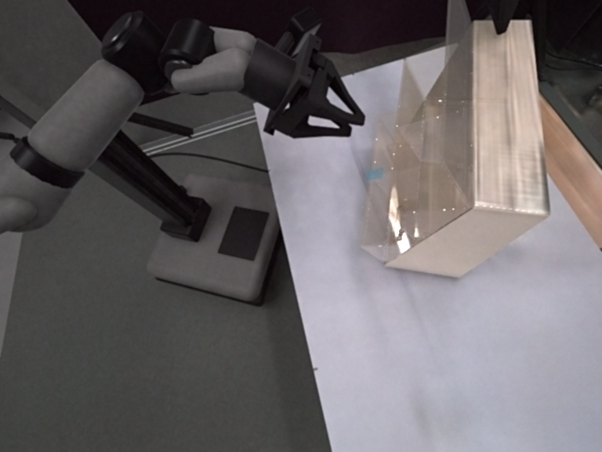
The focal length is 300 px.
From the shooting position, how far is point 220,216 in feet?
3.884

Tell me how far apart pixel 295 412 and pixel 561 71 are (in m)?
1.937

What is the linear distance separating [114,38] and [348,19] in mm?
1555

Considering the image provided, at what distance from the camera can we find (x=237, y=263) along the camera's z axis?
43.16 inches

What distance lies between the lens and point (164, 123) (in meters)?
1.501

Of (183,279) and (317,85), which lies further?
(183,279)

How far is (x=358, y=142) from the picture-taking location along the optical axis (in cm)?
63.0

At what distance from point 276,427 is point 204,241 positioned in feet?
2.350

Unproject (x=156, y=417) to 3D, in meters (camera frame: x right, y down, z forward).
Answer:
(-0.542, 0.715, 1.114)

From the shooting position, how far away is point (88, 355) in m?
1.244

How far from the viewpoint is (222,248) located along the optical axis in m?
1.122

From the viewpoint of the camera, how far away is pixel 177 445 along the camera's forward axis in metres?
1.068

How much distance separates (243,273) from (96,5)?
129.2cm

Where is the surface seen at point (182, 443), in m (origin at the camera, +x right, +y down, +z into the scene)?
(-0.426, 0.781, 1.067)

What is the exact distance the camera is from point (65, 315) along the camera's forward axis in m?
1.331

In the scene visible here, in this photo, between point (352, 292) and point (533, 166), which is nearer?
point (533, 166)

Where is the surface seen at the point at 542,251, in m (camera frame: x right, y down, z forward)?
(0.399, 0.042, 0.492)

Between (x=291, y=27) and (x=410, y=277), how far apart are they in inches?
16.08

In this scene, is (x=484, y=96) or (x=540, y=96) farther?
(x=540, y=96)

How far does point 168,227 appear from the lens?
3.615 feet

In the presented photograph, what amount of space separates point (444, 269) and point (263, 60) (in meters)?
0.393

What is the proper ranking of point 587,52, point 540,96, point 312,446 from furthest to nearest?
1. point 587,52
2. point 312,446
3. point 540,96

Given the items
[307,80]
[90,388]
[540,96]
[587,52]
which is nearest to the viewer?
[307,80]
